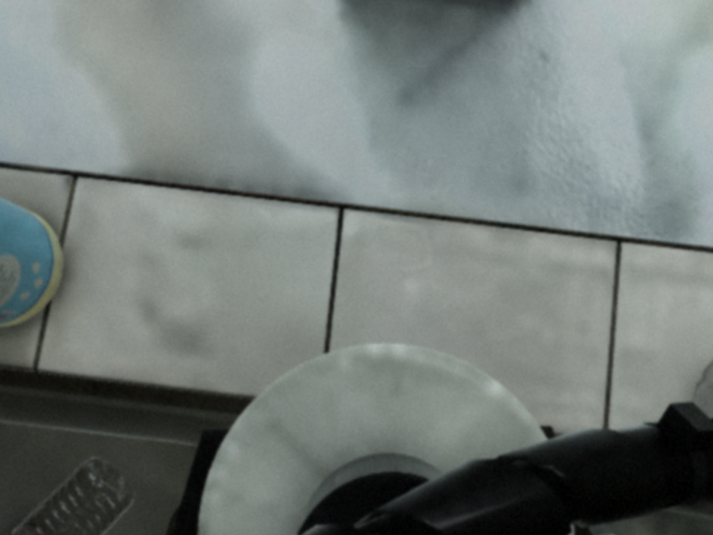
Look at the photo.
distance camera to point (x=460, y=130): 37.4 centimeters
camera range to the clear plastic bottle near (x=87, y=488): 61.8 centimeters
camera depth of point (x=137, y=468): 68.3 centimeters
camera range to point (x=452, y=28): 38.3 centimeters
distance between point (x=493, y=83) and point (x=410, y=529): 34.7 centimeters
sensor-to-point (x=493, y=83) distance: 37.8 centimeters
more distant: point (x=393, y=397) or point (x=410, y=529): point (x=393, y=397)
